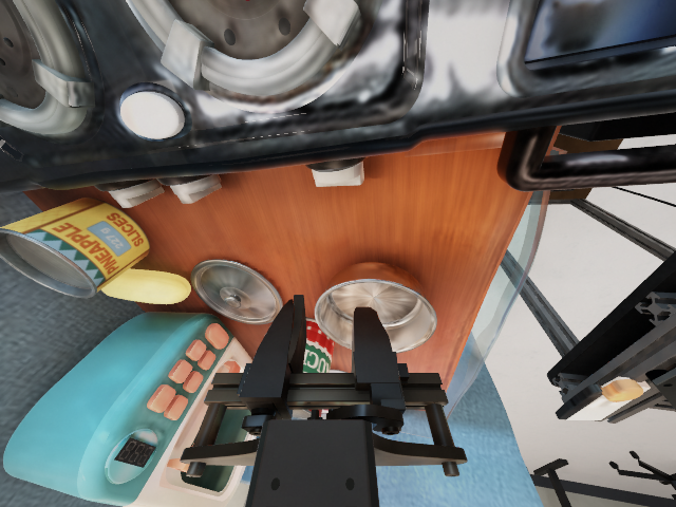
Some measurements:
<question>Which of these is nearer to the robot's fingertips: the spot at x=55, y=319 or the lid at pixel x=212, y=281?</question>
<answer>the lid at pixel x=212, y=281</answer>
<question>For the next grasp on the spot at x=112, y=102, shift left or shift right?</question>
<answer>left</answer>
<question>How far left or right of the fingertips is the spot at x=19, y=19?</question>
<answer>11.2 cm to the left</answer>
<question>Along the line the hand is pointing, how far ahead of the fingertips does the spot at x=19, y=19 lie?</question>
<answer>3.7 cm</answer>
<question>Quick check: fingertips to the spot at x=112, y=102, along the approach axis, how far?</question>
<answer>3.5 cm</answer>
